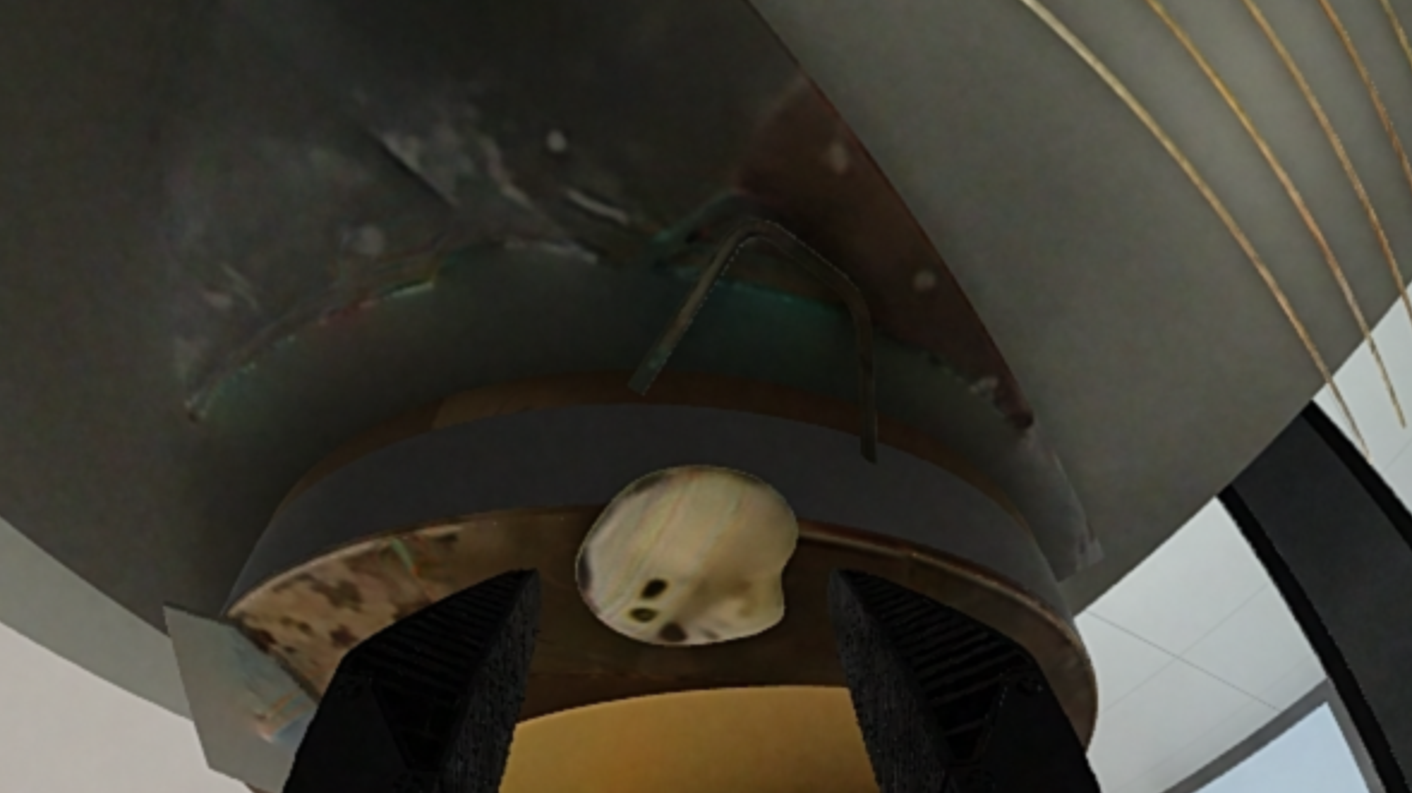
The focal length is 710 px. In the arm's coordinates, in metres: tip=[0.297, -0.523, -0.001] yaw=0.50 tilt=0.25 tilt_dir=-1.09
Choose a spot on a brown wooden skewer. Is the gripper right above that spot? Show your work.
Brown wooden skewer: pixel (1187, 166)
Where the gripper would land: (684, 554)
Gap right in the picture ≈ 0.164 m
Gap up in the picture ≈ 0.089 m
Picture right, in the arm's axes = (cos(yaw), sin(yaw)) = (cos(0.50), sin(0.50)) = (0.878, 0.479)
Picture up, in the arm's axes = (-sin(yaw), cos(yaw)) = (-0.479, 0.878)
Move = gap right × picture right + gap up × picture up = 0.164 × (0.878, 0.479) + 0.089 × (-0.479, 0.878) = (0.101, 0.157) m
New position = tip + move = (0.297, -0.523) + (0.101, 0.157) = (0.398, -0.366) m
Length of the move = √(0.101² + 0.157²) = 0.187 m
Lined up (within 0.02 m)? 0.187 ≥ 0.02, so no
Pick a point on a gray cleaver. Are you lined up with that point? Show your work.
Gray cleaver: pixel (238, 703)
Where the gripper would land: (684, 554)
Gap right in the picture ≈ -0.163 m
Gap up in the picture ≈ -0.084 m
Picture right, in the arm's axes = (cos(yaw), sin(yaw)) = (cos(0.50), sin(0.50)) = (0.878, 0.479)
Picture up, in the arm's axes = (-sin(yaw), cos(yaw)) = (-0.479, 0.878)
Move = gap right × picture right + gap up × picture up = -0.163 × (0.878, 0.479) + (-0.084) × (-0.479, 0.878) = (-0.103, -0.152) m
New position = tip + move = (0.297, -0.523) + (-0.103, -0.152) = (0.194, -0.675) m
Length of the move = √((-0.103)² + (-0.152)²) = 0.184 m
Lined up (within 0.02 m)? 0.184 ≥ 0.02, so no
